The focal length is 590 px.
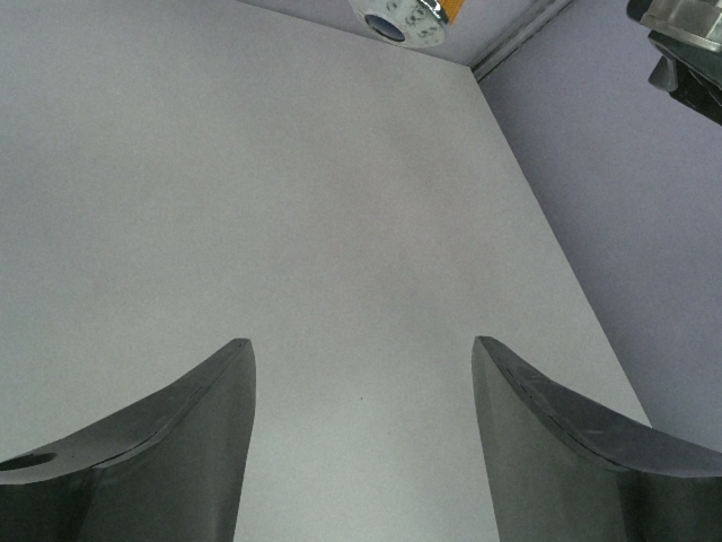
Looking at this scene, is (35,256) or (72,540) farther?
(35,256)

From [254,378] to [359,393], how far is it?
12.67 inches

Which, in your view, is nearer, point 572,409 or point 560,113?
point 572,409

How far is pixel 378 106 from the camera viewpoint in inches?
26.31

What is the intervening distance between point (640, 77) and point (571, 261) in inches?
10.37

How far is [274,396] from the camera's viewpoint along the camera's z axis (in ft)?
1.355

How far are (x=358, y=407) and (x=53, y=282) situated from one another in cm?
23.2

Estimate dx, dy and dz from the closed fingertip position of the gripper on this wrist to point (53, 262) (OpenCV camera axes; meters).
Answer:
(-0.186, -0.020, 0.214)

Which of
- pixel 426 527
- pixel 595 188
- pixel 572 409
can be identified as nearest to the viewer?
pixel 572 409

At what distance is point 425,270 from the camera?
589 millimetres

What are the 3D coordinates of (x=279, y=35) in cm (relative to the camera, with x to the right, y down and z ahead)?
(-8.5, -24.4, 60.8)

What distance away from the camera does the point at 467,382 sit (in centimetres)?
55.3

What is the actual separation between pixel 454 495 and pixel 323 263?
21.9 centimetres

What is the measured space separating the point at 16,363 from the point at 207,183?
0.195 m

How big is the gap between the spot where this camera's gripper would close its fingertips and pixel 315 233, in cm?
37.5

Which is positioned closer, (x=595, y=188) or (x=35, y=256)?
(x=35, y=256)

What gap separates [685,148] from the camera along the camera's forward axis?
0.745 meters

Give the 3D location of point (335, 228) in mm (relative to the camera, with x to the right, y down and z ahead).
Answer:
(-23, -38, 531)

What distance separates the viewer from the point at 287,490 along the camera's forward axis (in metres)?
0.387

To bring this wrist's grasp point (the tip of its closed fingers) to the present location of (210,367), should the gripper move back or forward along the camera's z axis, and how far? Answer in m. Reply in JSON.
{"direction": "back", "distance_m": 0.022}

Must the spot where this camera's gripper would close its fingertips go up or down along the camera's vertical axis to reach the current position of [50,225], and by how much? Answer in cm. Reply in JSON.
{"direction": "up", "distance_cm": 4.4}

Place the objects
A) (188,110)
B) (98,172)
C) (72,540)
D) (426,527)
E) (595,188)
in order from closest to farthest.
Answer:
(72,540) → (98,172) → (426,527) → (188,110) → (595,188)

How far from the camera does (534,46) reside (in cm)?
87.4

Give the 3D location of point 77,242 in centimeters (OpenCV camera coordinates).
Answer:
(-18.0, -1.8, 37.2)

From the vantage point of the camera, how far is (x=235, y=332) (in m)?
0.416

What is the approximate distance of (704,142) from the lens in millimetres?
730
